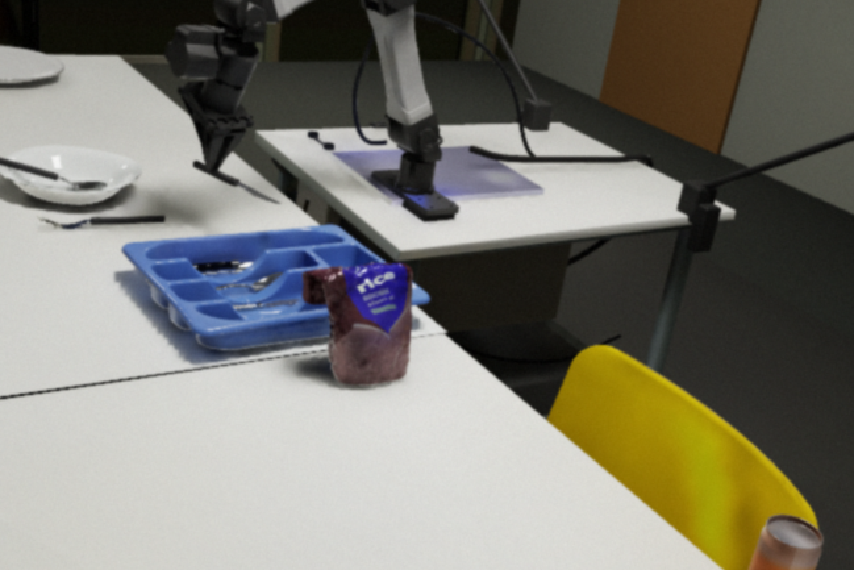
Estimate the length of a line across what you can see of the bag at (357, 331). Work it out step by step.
Physical size ~ 14.9 cm
Opposite edges: (357, 265), (357, 385)
Size in pixels = 385 - 265 = 120 px
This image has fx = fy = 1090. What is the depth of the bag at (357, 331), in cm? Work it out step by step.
Distance from the camera = focal length * physical size / size in pixels = 1090 * 14.9 / 120 = 135.3 cm
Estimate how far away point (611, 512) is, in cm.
119.0
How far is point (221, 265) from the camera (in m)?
1.594
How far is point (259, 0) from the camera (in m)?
1.545
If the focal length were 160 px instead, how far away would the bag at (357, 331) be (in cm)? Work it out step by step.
Distance from the camera = focal length * physical size / size in pixels = 160 * 14.9 / 120 = 19.9 cm
